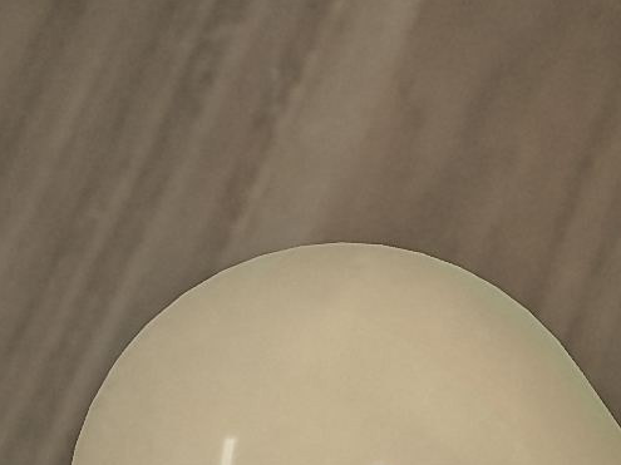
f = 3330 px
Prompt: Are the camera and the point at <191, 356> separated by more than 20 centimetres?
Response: yes

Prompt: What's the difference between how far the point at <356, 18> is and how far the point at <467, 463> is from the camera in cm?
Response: 11.8 centimetres

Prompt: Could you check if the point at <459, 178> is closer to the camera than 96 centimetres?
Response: yes

